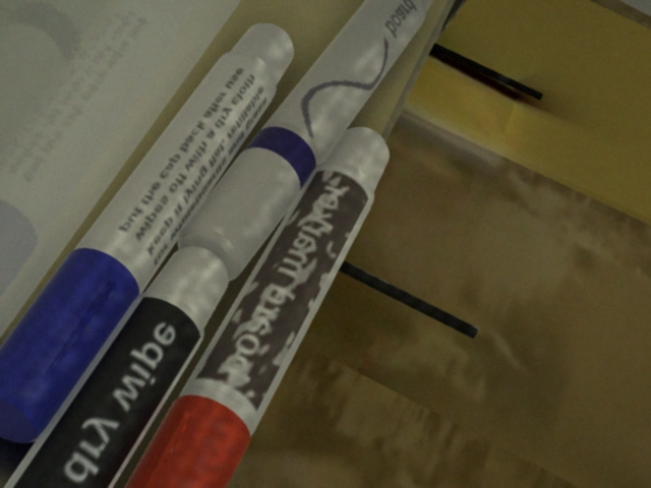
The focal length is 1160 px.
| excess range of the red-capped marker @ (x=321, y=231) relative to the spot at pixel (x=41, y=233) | 1.4in. |
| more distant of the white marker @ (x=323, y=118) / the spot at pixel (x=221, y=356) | The white marker @ (x=323, y=118). |
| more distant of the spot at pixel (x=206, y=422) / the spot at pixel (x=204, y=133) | The spot at pixel (x=204, y=133). |
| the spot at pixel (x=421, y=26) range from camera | 14.2in. |
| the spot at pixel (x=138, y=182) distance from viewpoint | 10.5in. |
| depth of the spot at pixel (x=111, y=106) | 9.5in. |
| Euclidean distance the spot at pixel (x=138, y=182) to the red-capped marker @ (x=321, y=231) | 1.7in. |
